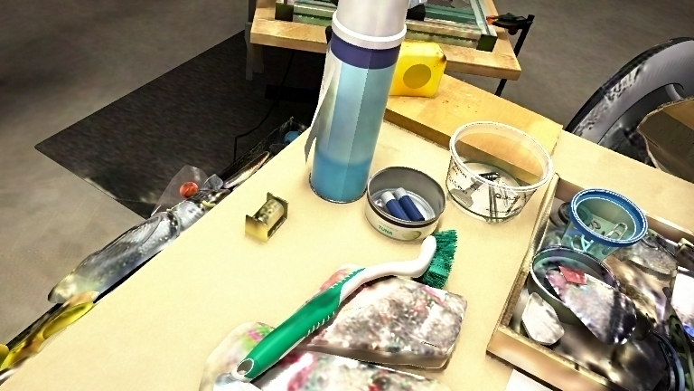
Operator: I need the actual distance from the tall spray can @ (363, 81) to the small metal roll @ (260, 230), not the on-screen one. Give it in centimetres. Number only.
Robot: 17.8
Operator: Farther one, the small metal roll @ (260, 230) or point (108, 71)?
Robot: point (108, 71)
Operator: how far away is the clear tub @ (482, 143) from the camera in this shot
Give it in centimetres. Number only.
Robot: 66.8
Operator: How far off is the blue cup @ (590, 212) from whoever took this picture? Give it in centimetres. Number only.
Robot: 60.5
Operator: Which is further into the scene, point (665, 67) or the tall spray can @ (363, 81)?
Robot: point (665, 67)
Operator: Where along the depth axis is point (213, 271), counting from the camera? Give it in centimetres. Number only.
Robot: 52.3
Operator: Any idea how far the clear tub @ (482, 143) is from point (179, 220)? Give it in centimetres. Number only.
Robot: 39.9
